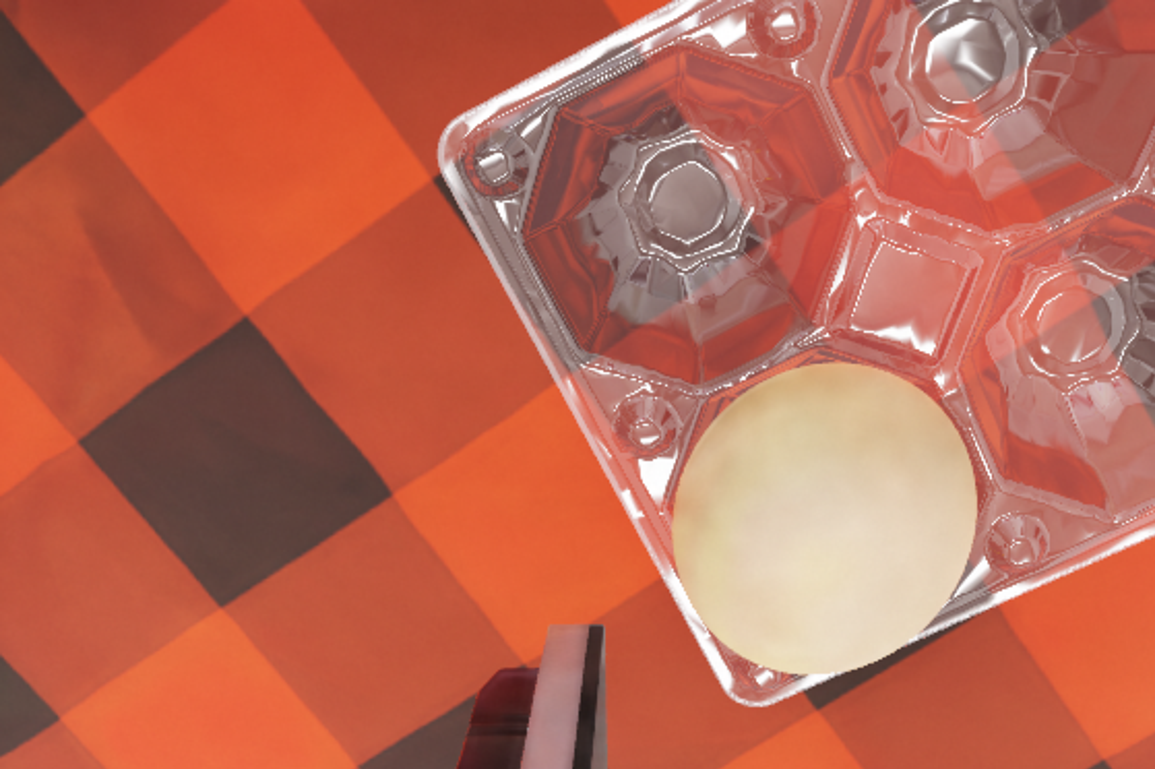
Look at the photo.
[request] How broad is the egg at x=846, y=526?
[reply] 42 millimeters
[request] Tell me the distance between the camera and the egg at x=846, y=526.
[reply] 180 millimeters
